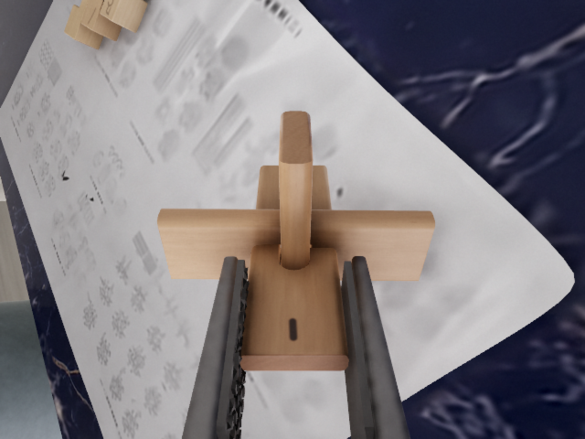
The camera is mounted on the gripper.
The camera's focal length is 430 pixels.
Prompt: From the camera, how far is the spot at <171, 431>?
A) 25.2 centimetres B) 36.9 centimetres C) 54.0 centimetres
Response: A

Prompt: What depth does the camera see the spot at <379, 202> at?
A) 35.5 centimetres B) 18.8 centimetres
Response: B

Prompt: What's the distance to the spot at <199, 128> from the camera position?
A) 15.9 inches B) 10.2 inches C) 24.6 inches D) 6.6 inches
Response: B

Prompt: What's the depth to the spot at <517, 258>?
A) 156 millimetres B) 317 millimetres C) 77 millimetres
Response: A

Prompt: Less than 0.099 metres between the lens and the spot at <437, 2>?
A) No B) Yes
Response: A

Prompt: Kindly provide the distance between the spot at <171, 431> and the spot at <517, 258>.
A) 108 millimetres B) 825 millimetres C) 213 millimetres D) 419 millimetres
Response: C

